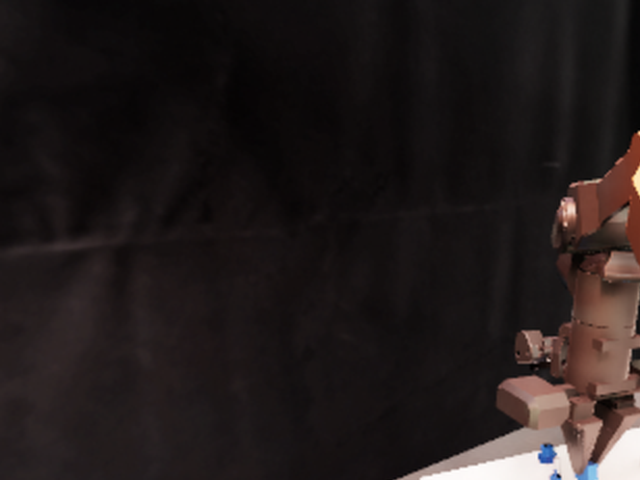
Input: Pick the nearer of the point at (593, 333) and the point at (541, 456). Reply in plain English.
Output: Going with the point at (593, 333).
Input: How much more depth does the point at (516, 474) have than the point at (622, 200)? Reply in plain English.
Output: The point at (516, 474) is 295 mm farther back.
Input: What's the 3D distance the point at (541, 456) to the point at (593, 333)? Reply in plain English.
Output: Around 271 mm.
